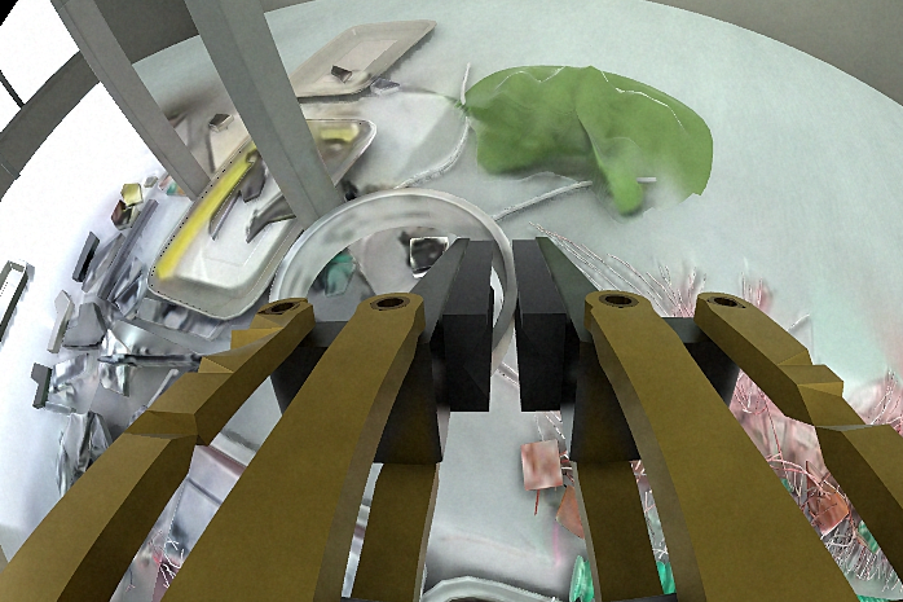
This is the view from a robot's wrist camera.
**Compute the x-y correction (tool frame, no approach) needed to point the gripper at the green bag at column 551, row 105.**
Right: 1.9 inches / up: 3.7 inches.

**Does the small wired plate at column 547, row 464 lie left or right of the jaws?**
Right.

**With 5 inches more along my pointing direction, would I still be short of the green bag? Yes or no?**
Yes.

**How big a vertical shift, in the gripper's own frame, aims the gripper at the small wired plate at column 547, row 464?**
Down: 5.1 inches.

